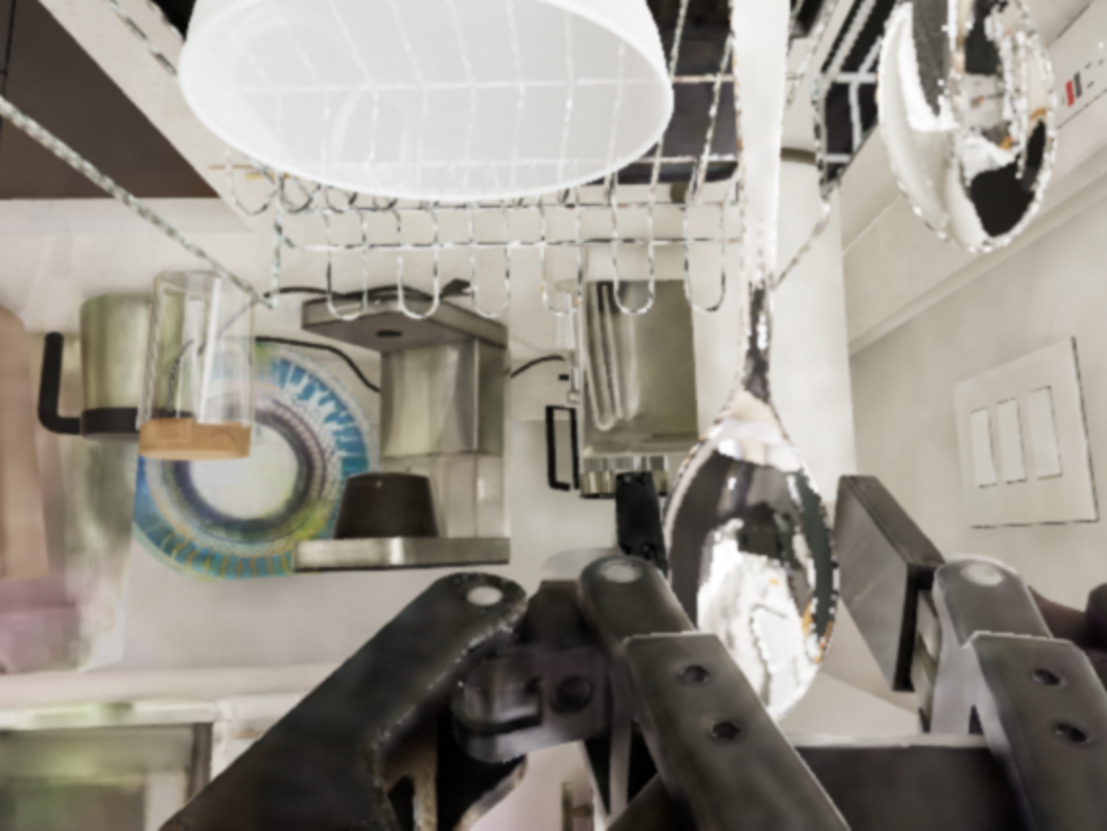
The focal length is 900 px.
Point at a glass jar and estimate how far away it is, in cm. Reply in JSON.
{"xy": [216, 385], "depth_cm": 97.1}
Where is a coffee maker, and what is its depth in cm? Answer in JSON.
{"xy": [453, 457], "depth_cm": 119.4}
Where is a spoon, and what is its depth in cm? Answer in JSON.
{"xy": [742, 476], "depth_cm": 16.8}
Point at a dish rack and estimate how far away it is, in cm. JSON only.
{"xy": [688, 20], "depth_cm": 44.8}
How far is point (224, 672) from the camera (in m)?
1.335
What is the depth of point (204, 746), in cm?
112.9
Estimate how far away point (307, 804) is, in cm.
8.0
